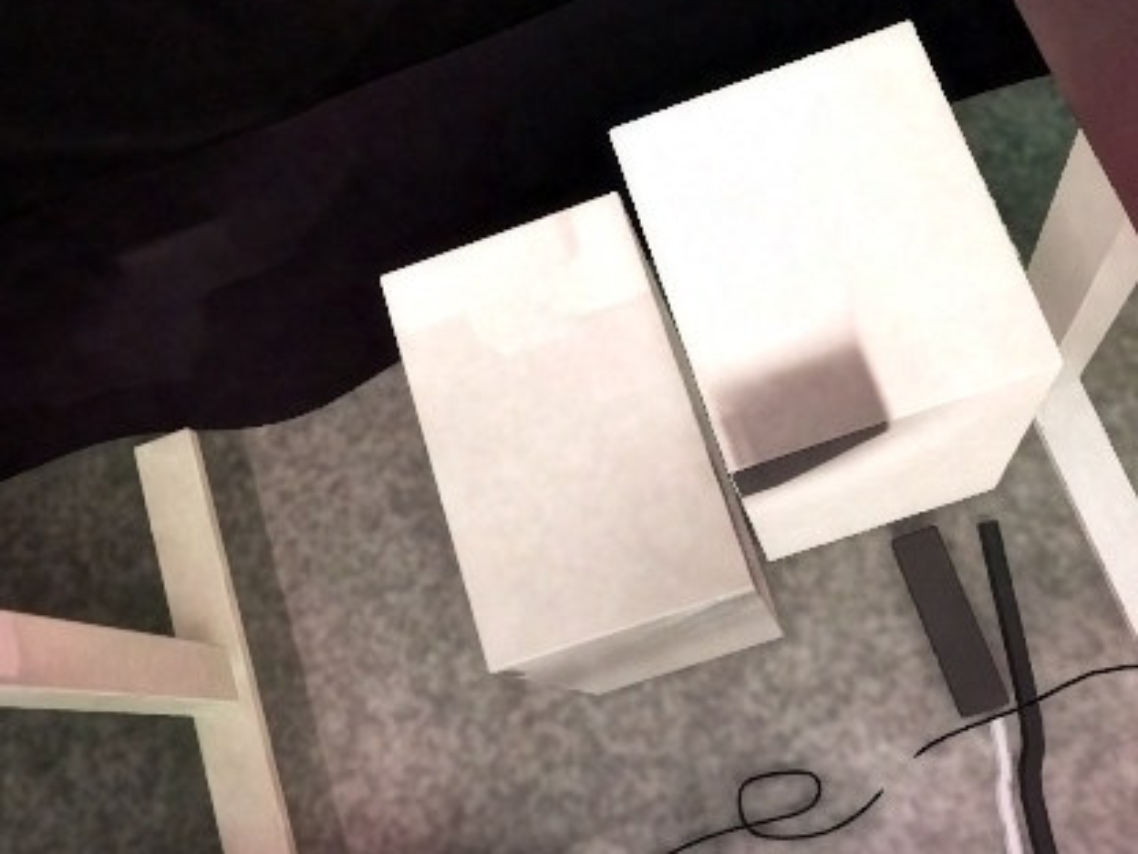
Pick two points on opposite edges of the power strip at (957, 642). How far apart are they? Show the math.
Actual size ≈ 20.2 cm
Opposite edges: (913, 534), (986, 711)
Size in pixels = √((986 − 913)² + (711 − 534)²) = 191 px
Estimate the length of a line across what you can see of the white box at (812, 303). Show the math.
Actual size ≈ 27.2 cm
Opposite edges: (686, 350), (1006, 233)
Size in pixels = √((1006 − 686)² + (350 − 233)²) = 341 px
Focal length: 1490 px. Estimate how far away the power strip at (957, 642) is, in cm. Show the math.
Depth = focal length × actual size ÷ size in pixels = 1490 × 20.2 ÷ 191 = 157.6 cm
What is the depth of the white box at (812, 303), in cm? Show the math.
Depth = focal length × actual size ÷ size in pixels = 1490 × 27.2 ÷ 341 = 118.9 cm
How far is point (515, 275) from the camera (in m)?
1.328
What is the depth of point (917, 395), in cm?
117.6
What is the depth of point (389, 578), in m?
1.851
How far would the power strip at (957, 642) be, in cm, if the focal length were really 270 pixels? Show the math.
Depth = focal length × actual size ÷ size in pixels = 270 × 20.2 ÷ 191 = 28.6 cm
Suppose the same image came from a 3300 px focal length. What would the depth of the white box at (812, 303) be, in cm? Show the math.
Depth = focal length × actual size ÷ size in pixels = 3300 × 27.2 ÷ 341 = 263.2 cm
